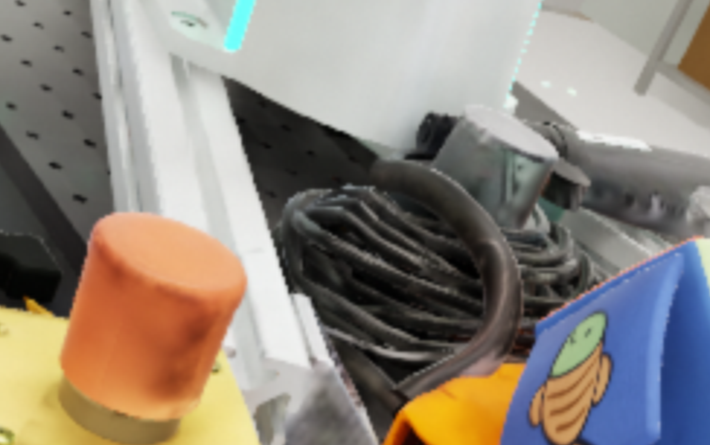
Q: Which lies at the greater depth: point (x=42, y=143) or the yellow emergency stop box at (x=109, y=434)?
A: Point (x=42, y=143)
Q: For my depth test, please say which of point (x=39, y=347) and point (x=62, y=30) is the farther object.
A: Point (x=62, y=30)
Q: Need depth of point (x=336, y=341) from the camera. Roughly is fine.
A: 52 cm
